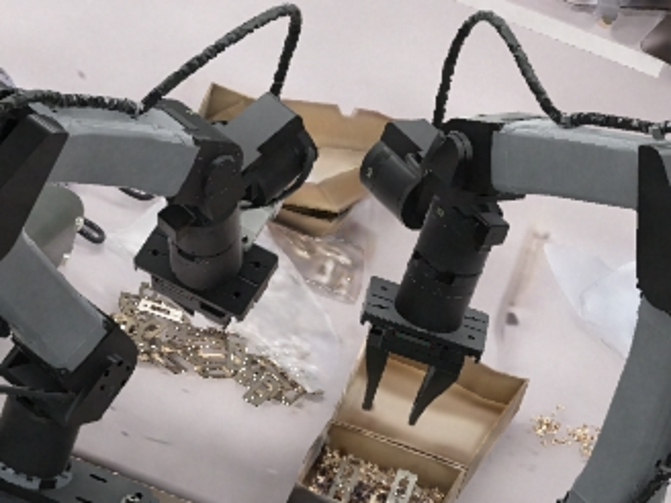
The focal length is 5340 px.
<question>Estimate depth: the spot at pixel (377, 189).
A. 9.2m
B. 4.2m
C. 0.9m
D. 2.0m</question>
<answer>B. 4.2m</answer>
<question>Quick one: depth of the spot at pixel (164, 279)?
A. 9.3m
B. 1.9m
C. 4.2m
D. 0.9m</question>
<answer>C. 4.2m</answer>
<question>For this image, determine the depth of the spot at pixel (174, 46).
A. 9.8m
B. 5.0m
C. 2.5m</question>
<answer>B. 5.0m</answer>
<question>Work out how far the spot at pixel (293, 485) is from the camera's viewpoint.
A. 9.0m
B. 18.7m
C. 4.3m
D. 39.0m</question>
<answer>C. 4.3m</answer>
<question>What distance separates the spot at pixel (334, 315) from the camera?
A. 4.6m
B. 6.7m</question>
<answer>A. 4.6m</answer>
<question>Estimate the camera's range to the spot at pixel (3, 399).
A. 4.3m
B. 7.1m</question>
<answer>A. 4.3m</answer>
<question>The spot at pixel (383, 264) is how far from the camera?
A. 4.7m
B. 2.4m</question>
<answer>A. 4.7m</answer>
